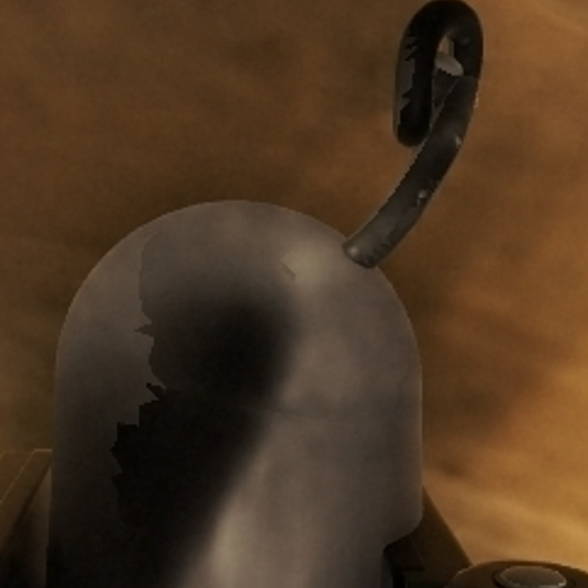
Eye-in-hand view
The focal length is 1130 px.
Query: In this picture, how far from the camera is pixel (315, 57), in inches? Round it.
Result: 5 inches
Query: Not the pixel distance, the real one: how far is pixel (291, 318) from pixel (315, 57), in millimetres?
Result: 41 millimetres
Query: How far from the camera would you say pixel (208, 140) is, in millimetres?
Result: 118 millimetres
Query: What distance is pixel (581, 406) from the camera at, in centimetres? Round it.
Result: 14 centimetres
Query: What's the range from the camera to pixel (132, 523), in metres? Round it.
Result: 0.09 metres
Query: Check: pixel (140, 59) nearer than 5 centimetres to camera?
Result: no
